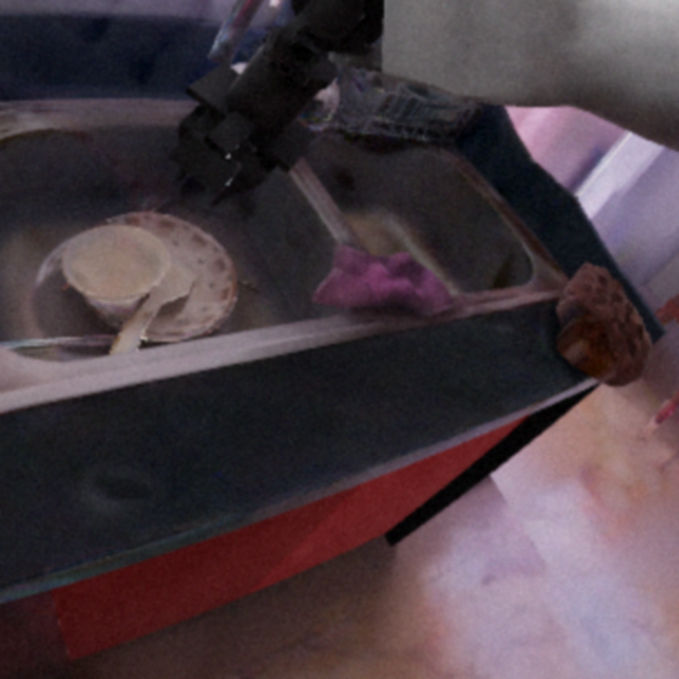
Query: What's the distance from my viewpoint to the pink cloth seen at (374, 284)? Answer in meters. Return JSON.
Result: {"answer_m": 0.568}
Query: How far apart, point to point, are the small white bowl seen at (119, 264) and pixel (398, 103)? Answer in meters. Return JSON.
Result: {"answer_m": 0.489}
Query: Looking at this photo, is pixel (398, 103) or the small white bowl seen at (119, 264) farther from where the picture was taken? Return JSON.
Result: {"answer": "pixel (398, 103)"}
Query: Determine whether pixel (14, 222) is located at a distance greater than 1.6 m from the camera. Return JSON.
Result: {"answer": false}
